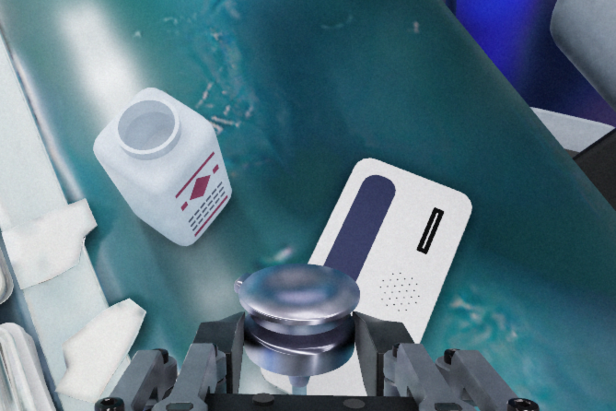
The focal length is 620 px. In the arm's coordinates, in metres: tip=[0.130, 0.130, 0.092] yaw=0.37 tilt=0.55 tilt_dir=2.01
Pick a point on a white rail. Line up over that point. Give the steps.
White rail: at (5, 135)
Where the gripper would land: (304, 375)
Offset right in the image ≈ -0.210 m
Offset up in the image ≈ 0.167 m
Image right, in the arm's axes = (cos(yaw), sin(yaw)) = (cos(0.37), sin(0.37)) = (0.932, 0.362)
Image up, in the arm's axes = (-sin(yaw), cos(yaw)) = (-0.362, 0.932)
Move = offset right × image right + offset up × image up = -0.210 × (0.932, 0.362) + 0.167 × (-0.362, 0.932) = (-0.256, 0.080) m
New position = tip + move = (0.130, 0.130) + (-0.256, 0.080) = (-0.126, 0.210) m
Distance to move = √((-0.256)² + 0.080²) = 0.268 m
Already lined up (within 0.02 m)? 0.268 ≥ 0.02, so no
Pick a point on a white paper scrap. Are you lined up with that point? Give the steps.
White paper scrap: at (87, 373)
Where the gripper would land: (304, 375)
Offset right in the image ≈ -0.128 m
Offset up in the image ≈ 0.001 m
Image right, in the arm's axes = (cos(yaw), sin(yaw)) = (cos(0.37), sin(0.37)) = (0.932, 0.362)
Image up, in the arm's axes = (-sin(yaw), cos(yaw)) = (-0.362, 0.932)
Move = offset right × image right + offset up × image up = -0.128 × (0.932, 0.362) + 0.001 × (-0.362, 0.932) = (-0.120, -0.045) m
New position = tip + move = (0.130, 0.130) + (-0.120, -0.045) = (0.010, 0.085) m
Distance to move = √((-0.120)² + (-0.045)²) = 0.128 m
Lined up (within 0.02 m)? 0.128 ≥ 0.02, so no
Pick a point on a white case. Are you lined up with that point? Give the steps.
White case: at (42, 393)
Where the gripper would land: (304, 375)
Offset right in the image ≈ -0.151 m
Offset up in the image ≈ -0.011 m
Image right, in the arm's axes = (cos(yaw), sin(yaw)) = (cos(0.37), sin(0.37)) = (0.932, 0.362)
Image up, in the arm's axes = (-sin(yaw), cos(yaw)) = (-0.362, 0.932)
Move = offset right × image right + offset up × image up = -0.151 × (0.932, 0.362) + (-0.011) × (-0.362, 0.932) = (-0.137, -0.065) m
New position = tip + move = (0.130, 0.130) + (-0.137, -0.065) = (-0.007, 0.065) m
Distance to move = √((-0.137)² + (-0.065)²) = 0.152 m
Lined up (within 0.02 m)? 0.152 ≥ 0.02, so no
